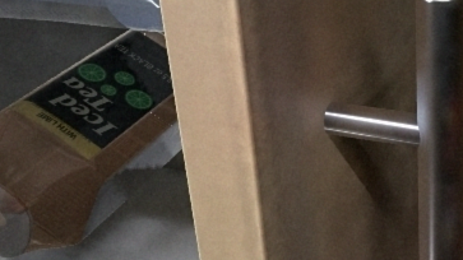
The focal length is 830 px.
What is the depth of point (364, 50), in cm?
23.0
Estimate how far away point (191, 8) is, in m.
0.163
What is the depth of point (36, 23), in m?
0.535
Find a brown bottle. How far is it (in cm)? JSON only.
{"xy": [64, 125], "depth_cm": 40.5}
